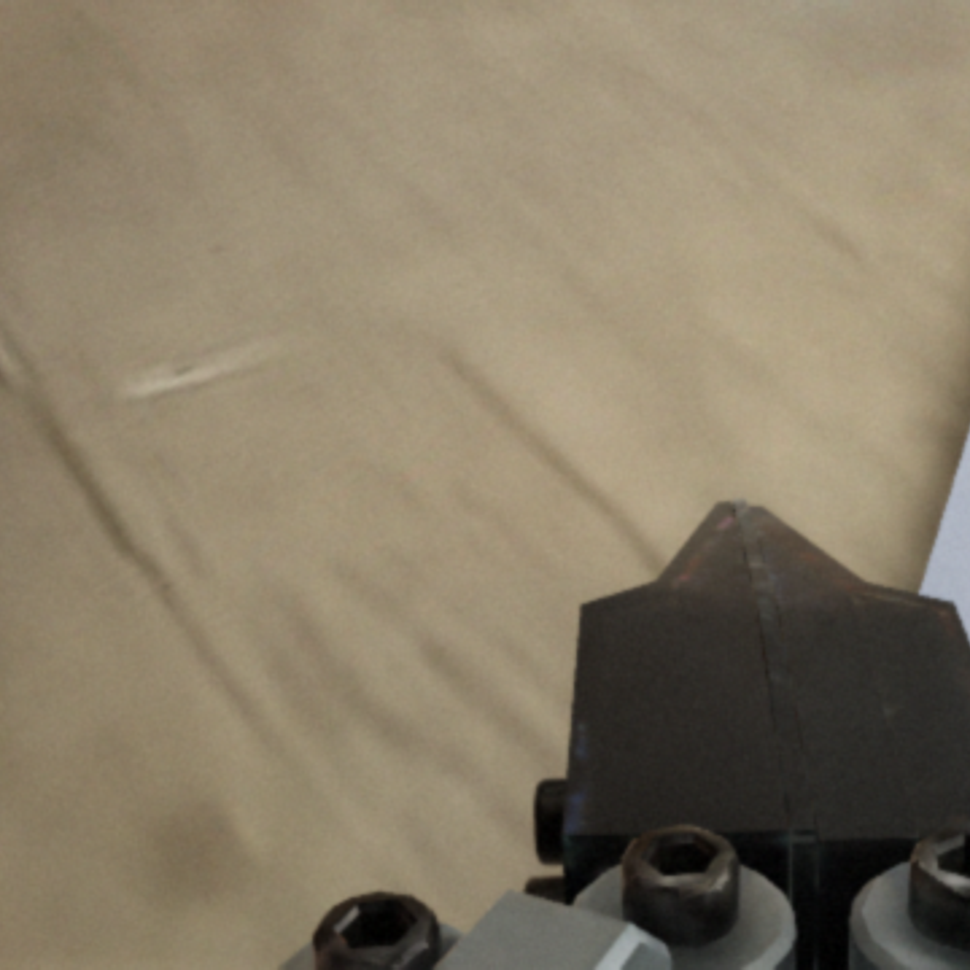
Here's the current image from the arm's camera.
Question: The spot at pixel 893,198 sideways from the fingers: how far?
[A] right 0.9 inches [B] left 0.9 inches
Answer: [A]

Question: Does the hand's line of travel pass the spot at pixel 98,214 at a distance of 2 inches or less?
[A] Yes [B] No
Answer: [B]

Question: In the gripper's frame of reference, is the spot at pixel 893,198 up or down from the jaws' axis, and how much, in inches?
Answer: Up 0.5 inches

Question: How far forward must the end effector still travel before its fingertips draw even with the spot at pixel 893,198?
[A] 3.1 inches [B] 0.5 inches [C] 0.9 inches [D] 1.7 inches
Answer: [A]

